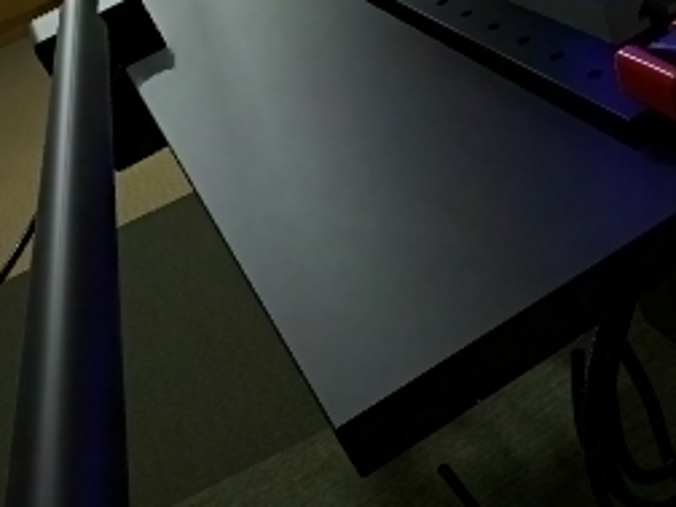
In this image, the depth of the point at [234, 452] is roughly 1411 millimeters.
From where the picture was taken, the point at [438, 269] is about 289 millimeters away.
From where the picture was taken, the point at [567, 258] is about 268 millimeters away.
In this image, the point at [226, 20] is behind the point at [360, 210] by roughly 232 millimeters.
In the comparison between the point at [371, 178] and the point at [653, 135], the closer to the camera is the point at [653, 135].
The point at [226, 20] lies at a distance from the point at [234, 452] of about 959 millimeters.
